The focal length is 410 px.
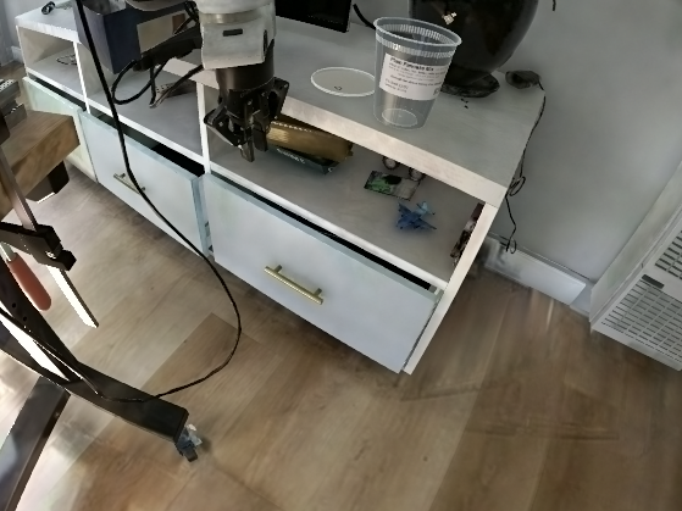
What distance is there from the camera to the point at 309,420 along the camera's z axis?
852 millimetres

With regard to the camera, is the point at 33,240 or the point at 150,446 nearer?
the point at 33,240

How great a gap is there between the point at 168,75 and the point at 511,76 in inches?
36.83

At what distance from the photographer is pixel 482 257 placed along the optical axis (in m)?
1.220

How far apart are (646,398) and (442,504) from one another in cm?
73.0

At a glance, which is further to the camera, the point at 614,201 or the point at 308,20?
the point at 614,201

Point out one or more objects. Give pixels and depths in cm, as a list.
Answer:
- clear plastic tub (420,61): 44.5 cm
- round disc (341,87): 60.5 cm
- picture card (382,183): 77.8 cm
- potted plant (445,1): 51.4 cm

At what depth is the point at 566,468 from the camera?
0.795m

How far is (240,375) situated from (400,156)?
0.641 metres

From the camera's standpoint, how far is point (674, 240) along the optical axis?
0.704 m

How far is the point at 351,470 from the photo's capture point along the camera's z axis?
784 mm

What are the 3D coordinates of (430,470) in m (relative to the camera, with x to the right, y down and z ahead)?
(0.193, 0.475, 0.795)

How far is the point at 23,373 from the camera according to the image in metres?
0.788

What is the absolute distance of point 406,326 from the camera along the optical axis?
70.8cm

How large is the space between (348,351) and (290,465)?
31.7 cm

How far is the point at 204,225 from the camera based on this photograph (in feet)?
2.960

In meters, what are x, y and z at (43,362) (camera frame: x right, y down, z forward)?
(-0.612, 0.230, 0.660)

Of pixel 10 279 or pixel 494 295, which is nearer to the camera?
pixel 10 279
